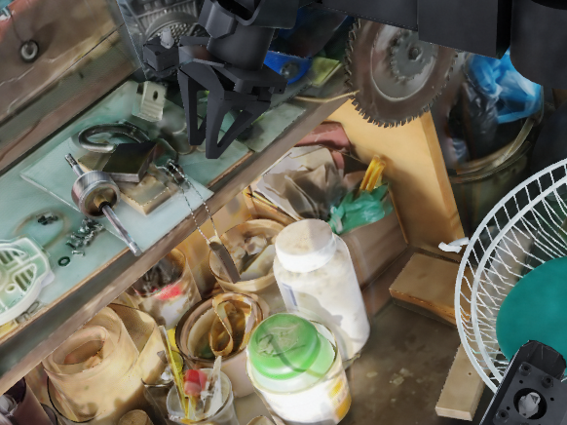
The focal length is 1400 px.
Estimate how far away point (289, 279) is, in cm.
158.9
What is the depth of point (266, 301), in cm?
169.3
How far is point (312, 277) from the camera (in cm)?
157.9
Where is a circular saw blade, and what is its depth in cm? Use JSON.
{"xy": [386, 94], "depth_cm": 151.3}
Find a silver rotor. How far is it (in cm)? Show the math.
Location: (103, 197)
Endpoints: (86, 217), (119, 192)
Apparent size = √((119 − 86)² + (217 − 192)²) = 41 px
Physical size ≈ 4.2 cm
Distance from the camera = focal length × physical size / apparent size = 1400 × 4.2 / 41 = 143.4 cm
